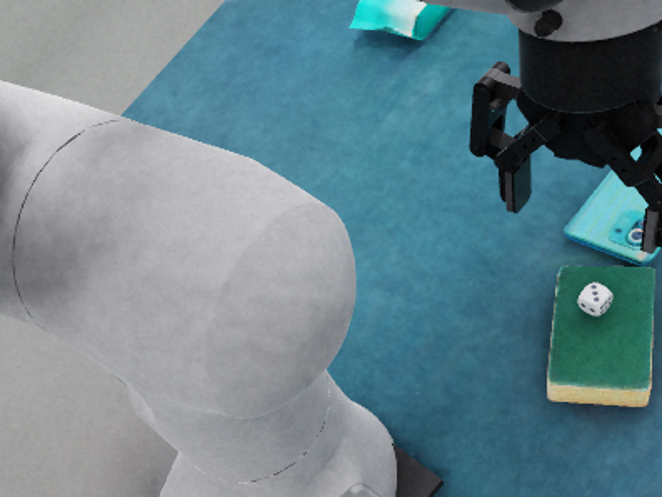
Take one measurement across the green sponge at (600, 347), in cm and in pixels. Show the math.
True size ≈ 10.7 cm
Edges: (598, 403), (603, 267)
Size in pixels = sqrt((603 - 598)^2 + (403 - 267)^2) = 136 px
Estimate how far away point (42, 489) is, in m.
1.65
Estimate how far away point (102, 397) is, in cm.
171.3
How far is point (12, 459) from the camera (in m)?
1.72
